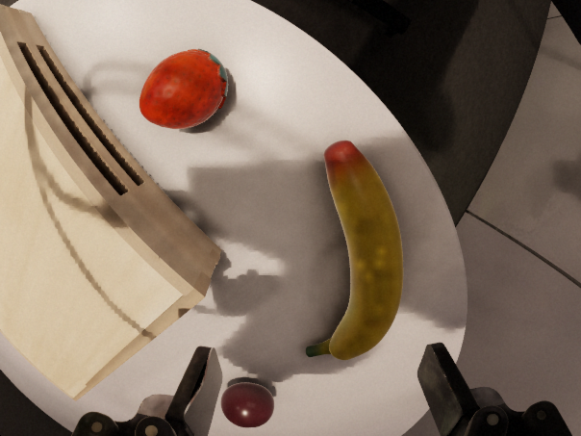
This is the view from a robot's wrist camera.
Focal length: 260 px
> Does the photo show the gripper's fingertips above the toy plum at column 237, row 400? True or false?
True.
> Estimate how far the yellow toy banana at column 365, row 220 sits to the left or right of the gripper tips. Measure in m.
Laterally, the yellow toy banana at column 365, row 220 lies away from the gripper tips by 0.026 metres to the right.
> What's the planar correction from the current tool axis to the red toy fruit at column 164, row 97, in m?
To line the gripper up with the red toy fruit at column 164, row 97 in its own frame, it should move 0.073 metres to the left and 0.107 metres up.
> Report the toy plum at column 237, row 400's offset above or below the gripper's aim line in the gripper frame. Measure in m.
From the hand camera's perspective, the toy plum at column 237, row 400 is offset from the gripper centerline by 0.138 metres down.
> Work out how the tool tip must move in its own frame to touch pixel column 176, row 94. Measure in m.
Measured from the fingertips in the gripper's own frame, pixel column 176, row 94 lies 0.067 metres to the left, 0.108 metres up and 0.030 metres forward.
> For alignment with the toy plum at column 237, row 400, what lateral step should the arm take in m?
The left/right displacement of the toy plum at column 237, row 400 relative to the tool tip is 0.071 metres to the left.
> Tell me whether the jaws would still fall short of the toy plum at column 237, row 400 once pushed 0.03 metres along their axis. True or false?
True
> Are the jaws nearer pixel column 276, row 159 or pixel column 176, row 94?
Comparing distances from the fingertips to pixel column 276, row 159 and to pixel column 176, row 94, the shorter one belongs to pixel column 276, row 159.
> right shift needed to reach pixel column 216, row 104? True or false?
False
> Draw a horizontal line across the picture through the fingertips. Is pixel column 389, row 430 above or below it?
Pixel column 389, row 430 appears below the fingertips in the picture.
